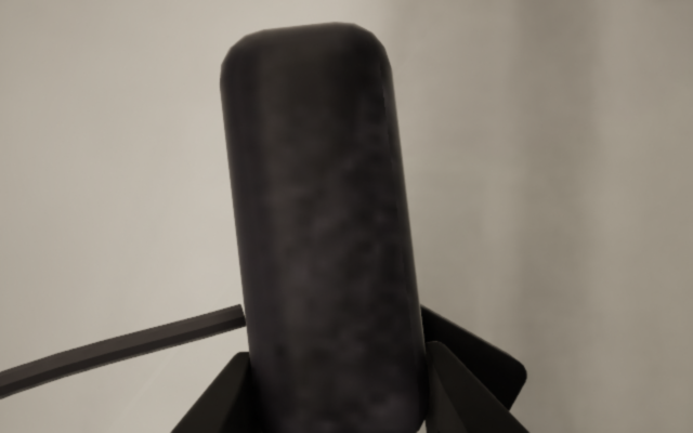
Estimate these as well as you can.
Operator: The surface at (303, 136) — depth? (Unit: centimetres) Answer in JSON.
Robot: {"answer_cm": 9.2}
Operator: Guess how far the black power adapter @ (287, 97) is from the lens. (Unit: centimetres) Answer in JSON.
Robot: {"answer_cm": 9.2}
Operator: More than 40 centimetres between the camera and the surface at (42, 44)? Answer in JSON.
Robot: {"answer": false}
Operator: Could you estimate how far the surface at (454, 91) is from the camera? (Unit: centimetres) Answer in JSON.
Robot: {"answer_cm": 29.8}
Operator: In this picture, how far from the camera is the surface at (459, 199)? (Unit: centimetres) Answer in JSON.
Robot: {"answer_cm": 28.4}
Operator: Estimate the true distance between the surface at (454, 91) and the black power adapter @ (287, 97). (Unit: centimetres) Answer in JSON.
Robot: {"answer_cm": 21.9}
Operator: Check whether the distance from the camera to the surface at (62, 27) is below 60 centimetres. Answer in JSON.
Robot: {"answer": true}
